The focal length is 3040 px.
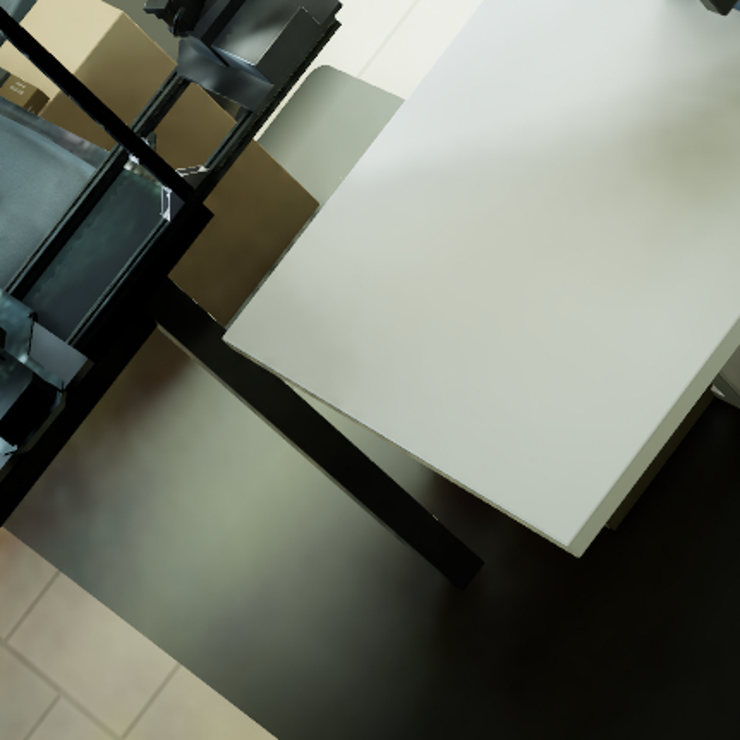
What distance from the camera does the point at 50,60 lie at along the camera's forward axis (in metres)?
3.397

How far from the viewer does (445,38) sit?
4738 mm

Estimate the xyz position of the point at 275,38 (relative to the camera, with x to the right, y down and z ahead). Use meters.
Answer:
(-0.111, -0.388, 3.559)

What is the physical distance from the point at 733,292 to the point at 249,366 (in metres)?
0.854

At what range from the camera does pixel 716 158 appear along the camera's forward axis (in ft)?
10.432

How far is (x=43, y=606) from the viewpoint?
456.2cm

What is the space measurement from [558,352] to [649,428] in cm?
17.2

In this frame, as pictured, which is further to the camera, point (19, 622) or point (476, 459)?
point (19, 622)

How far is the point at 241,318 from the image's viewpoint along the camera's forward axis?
348.7cm

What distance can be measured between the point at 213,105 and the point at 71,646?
32.56 inches

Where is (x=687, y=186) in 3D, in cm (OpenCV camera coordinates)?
(33.1, -19.2, 318.3)

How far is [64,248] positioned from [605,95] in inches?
29.21

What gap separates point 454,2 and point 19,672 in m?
1.243

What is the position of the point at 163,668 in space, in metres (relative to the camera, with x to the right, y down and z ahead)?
(-0.293, 0.425, 4.338)

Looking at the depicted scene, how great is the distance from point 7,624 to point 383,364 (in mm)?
1454

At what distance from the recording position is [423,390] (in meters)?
3.247

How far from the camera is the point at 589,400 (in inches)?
121.94

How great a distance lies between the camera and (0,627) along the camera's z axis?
15.069 feet

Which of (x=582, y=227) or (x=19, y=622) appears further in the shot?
(x=19, y=622)

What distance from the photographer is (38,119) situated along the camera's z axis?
387.6 centimetres
